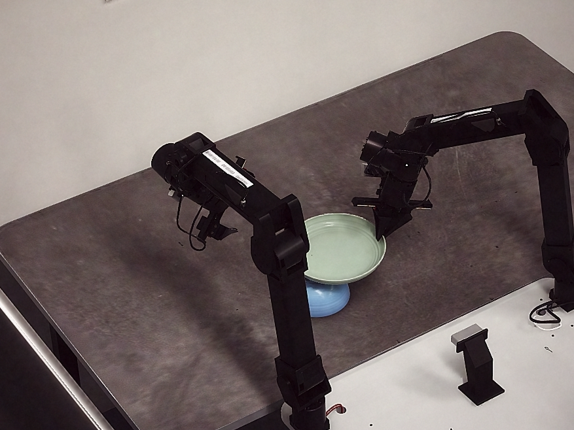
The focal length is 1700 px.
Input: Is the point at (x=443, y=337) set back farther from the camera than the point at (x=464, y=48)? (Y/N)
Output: N
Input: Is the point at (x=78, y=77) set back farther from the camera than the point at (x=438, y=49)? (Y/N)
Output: N
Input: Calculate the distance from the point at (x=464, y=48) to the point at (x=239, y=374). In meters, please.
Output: approx. 1.2 meters
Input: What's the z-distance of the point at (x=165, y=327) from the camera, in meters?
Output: approx. 3.3 meters
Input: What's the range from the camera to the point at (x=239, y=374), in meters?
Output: approx. 3.2 meters
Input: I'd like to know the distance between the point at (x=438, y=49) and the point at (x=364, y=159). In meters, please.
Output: approx. 0.8 meters
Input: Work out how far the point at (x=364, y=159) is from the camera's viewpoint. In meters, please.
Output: approx. 3.3 meters
